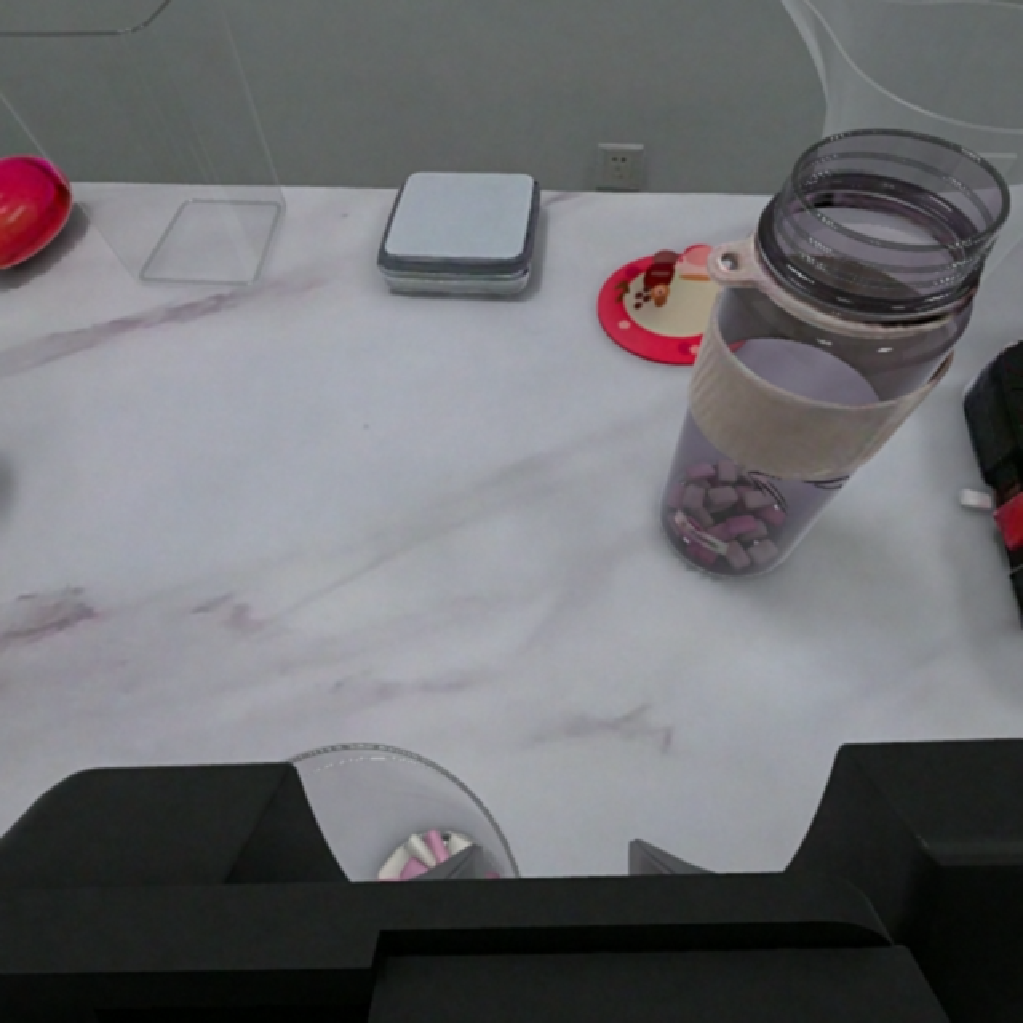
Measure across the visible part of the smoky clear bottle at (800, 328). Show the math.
Physical size: about 8.9 cm
Opposite edges: (711, 251), (905, 420)
Size in the image = sqrt((905 - 711)^2 + (420 - 251)^2) = 257 px
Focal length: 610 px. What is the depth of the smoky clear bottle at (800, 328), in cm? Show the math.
Depth = focal length * physical size / size in the image = 610 * 8.9 / 257 = 21.1 cm
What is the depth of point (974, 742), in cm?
4.6
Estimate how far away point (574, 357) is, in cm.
42.4
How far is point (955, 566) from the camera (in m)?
0.33
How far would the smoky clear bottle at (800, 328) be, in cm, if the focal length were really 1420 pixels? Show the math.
Depth = focal length * physical size / size in the image = 1420 * 8.9 / 257 = 49.2 cm
